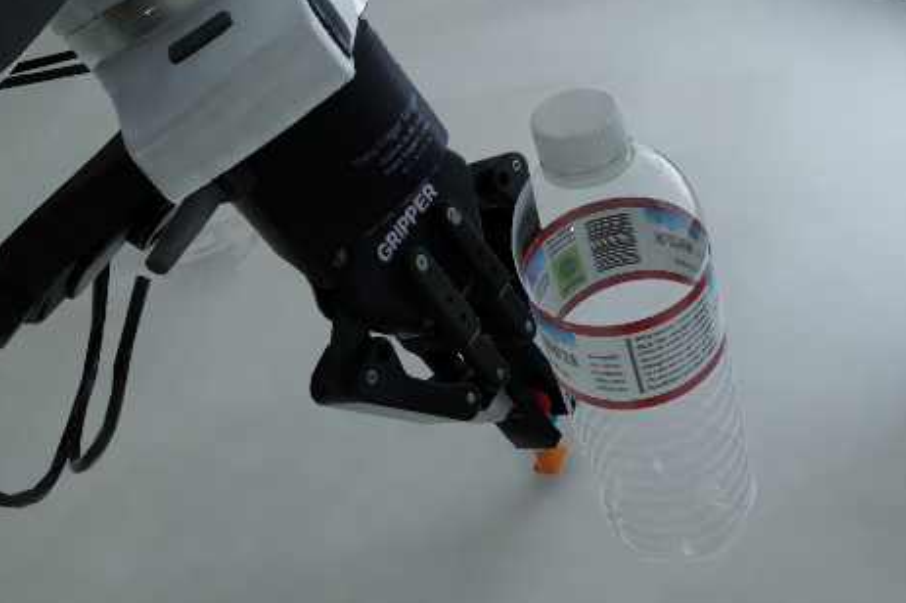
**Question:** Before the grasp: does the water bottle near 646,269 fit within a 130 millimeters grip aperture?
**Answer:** Yes.

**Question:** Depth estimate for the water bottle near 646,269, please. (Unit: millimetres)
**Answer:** About 349 millimeters.

